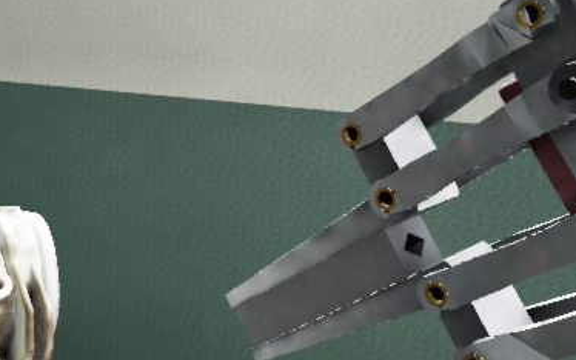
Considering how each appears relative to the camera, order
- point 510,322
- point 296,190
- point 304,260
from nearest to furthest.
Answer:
point 510,322 < point 304,260 < point 296,190

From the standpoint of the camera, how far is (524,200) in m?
1.142

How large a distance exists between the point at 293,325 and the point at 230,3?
1075 millimetres

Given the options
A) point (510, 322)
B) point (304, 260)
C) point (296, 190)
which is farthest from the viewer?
point (296, 190)

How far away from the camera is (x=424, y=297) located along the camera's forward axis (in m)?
0.214

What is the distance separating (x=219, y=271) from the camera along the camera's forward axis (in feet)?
4.494

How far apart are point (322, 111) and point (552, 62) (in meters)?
1.054

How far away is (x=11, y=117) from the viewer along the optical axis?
59.52 inches

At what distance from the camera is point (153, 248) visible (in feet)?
4.660

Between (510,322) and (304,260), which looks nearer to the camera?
(510,322)

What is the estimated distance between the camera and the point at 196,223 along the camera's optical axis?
1.373 m

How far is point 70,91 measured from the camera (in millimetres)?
1441

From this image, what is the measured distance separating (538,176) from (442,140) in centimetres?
12.8

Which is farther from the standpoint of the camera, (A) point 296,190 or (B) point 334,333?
(A) point 296,190

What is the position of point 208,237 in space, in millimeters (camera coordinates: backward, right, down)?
(-1367, -129, 93)

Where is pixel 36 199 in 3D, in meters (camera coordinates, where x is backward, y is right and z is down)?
(-1.519, -0.462, 0.037)

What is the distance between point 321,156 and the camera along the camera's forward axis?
4.118 feet

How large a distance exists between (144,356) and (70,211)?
285mm

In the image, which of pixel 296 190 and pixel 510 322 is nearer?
pixel 510 322

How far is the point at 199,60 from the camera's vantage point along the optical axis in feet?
4.316

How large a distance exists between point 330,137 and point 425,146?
3.326 ft

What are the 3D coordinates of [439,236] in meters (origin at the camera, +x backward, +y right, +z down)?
(-1.200, 0.206, 0.076)

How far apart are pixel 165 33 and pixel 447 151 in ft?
3.861
